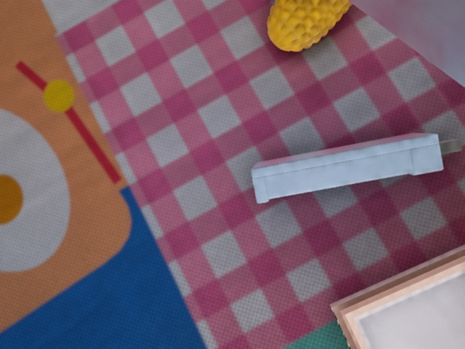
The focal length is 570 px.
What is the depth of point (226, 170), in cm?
26.9
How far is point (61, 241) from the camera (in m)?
0.274
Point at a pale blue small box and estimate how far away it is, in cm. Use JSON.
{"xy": [376, 155], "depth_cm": 21.5}
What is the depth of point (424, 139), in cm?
21.3
